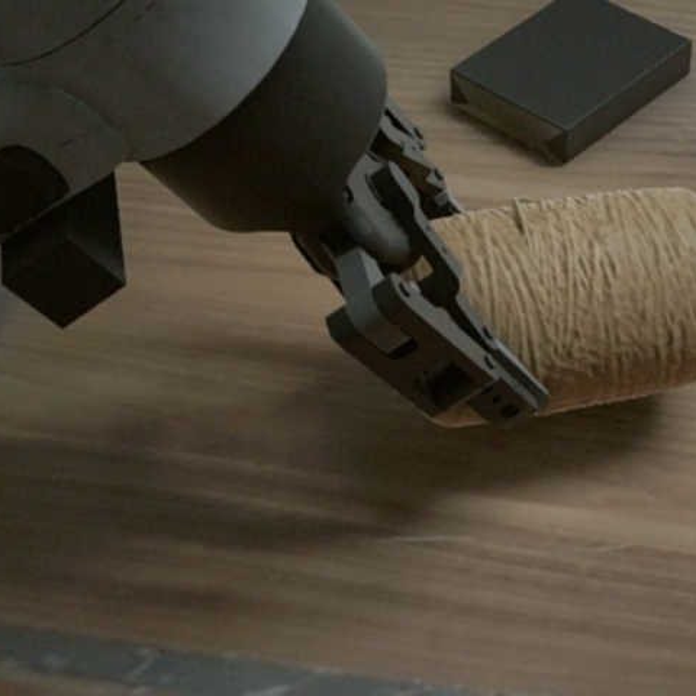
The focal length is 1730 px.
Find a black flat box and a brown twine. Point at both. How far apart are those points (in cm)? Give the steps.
Black flat box: at (580, 55), depth ≈ 76.7 cm
Brown twine: at (582, 308), depth ≈ 57.3 cm
Difference across the image ≈ 11.7 cm
Depth difference = 76.7 - 57.3 = 19.4 cm
Straight-line distance = √(difference across the image² + depth difference²) = √(11.7² + 19.4²) = 22.7 cm
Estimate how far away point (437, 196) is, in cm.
61.5
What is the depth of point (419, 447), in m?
0.631
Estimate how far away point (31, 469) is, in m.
0.630
